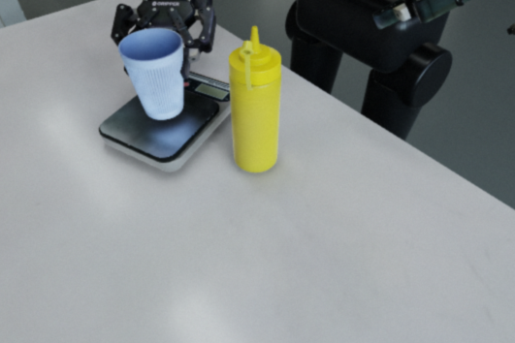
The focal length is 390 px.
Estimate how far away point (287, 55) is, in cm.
215.5
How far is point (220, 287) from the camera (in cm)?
42.4
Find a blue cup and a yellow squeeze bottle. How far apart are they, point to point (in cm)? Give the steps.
Blue cup: at (155, 68), depth ≈ 47.9 cm
Yellow squeeze bottle: at (259, 148), depth ≈ 50.6 cm
Offset across the image ≈ 16.3 cm
Depth offset = 50.6 - 47.9 = 2.7 cm
Distance = √(offset across the image² + depth offset²) = √(16.3² + 2.7²) = 16.5 cm
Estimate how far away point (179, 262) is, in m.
0.45
